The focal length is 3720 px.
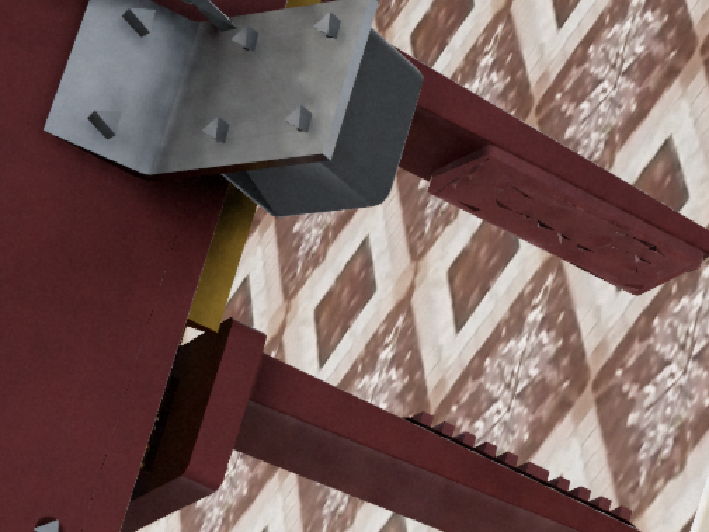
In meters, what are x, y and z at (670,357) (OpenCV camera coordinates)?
(0.221, 0.064, 2.600)

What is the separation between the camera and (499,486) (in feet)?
1.917

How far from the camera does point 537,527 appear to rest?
0.592 m

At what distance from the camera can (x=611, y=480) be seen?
2601 millimetres

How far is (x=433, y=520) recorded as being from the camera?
599 mm

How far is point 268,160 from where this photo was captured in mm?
540

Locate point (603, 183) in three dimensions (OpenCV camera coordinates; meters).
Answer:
(0.041, -0.014, 0.610)

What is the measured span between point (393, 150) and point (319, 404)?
4.7cm

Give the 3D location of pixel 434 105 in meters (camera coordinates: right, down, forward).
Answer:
(0.013, -0.026, 0.598)

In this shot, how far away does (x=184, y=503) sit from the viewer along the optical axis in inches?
22.10

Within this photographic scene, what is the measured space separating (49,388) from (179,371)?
0.037 m

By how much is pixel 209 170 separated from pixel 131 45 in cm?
2.6

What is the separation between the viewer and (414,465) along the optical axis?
57.9 cm

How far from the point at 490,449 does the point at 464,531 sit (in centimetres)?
2.0

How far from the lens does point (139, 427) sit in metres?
0.545

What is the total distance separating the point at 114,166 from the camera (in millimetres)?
555

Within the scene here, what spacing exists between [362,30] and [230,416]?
2.43 inches
